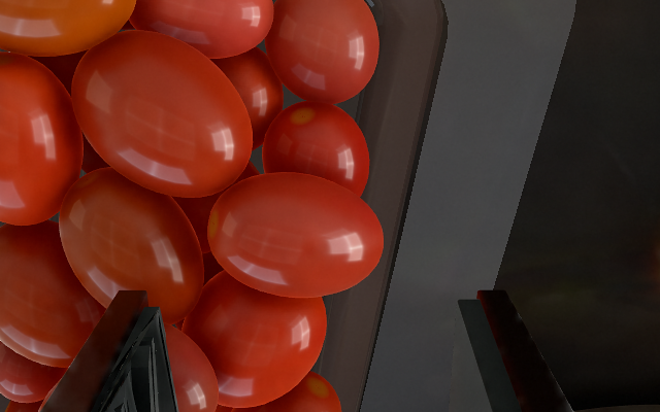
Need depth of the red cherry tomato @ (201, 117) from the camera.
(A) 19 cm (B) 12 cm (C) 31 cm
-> B
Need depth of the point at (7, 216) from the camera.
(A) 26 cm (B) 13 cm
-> B
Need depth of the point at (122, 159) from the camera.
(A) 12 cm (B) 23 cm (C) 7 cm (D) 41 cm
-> A
